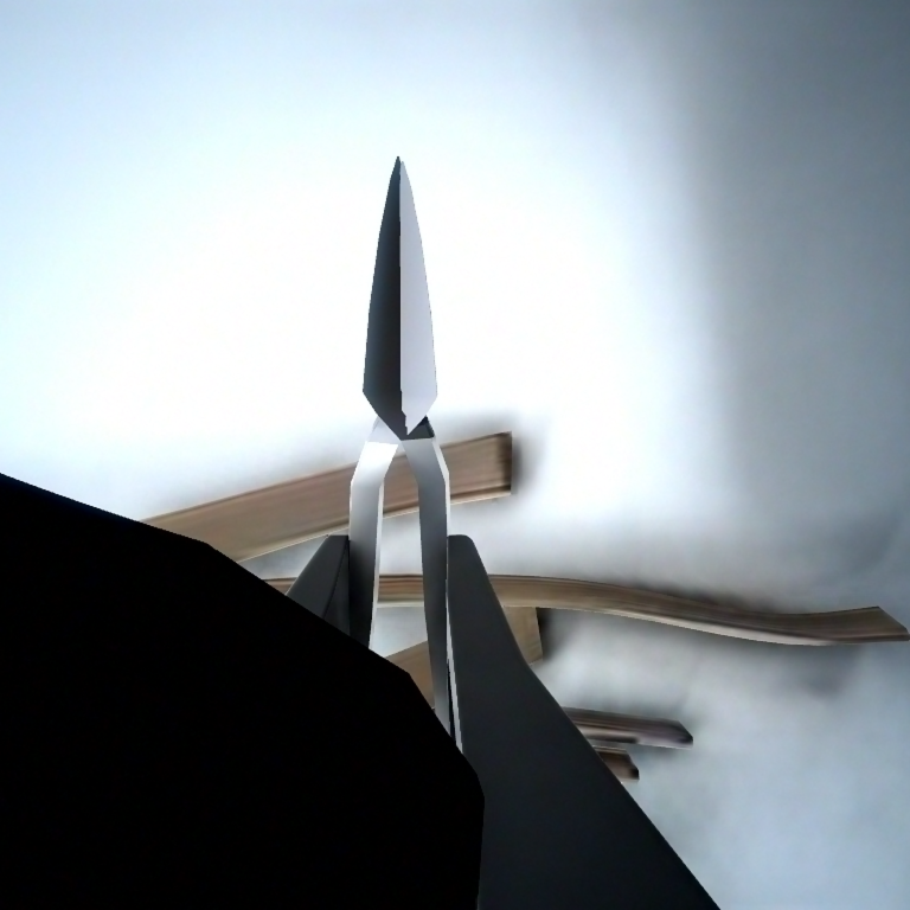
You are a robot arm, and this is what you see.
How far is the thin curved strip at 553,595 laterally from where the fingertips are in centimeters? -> 3.3 right
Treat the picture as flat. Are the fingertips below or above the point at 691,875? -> above
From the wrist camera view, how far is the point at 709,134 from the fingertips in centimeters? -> 15.3
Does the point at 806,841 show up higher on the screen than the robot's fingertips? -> no
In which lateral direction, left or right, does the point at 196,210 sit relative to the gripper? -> left
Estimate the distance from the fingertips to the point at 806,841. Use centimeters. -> 18.9
